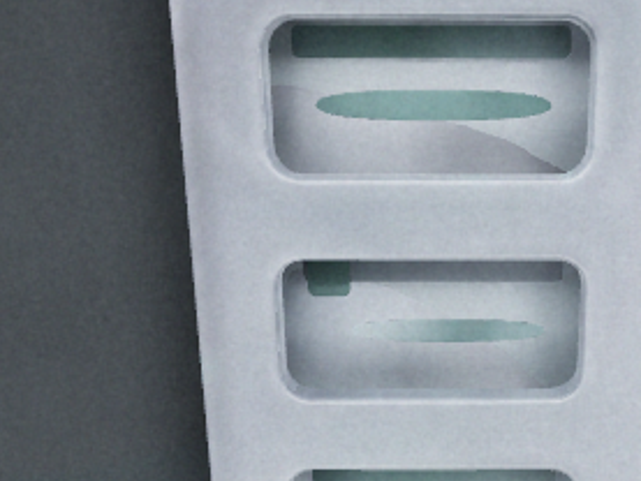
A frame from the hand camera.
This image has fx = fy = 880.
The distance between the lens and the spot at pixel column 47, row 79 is eleven centimetres.
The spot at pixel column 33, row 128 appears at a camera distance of eleven centimetres.
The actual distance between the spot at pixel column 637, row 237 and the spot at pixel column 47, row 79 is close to seven centimetres.
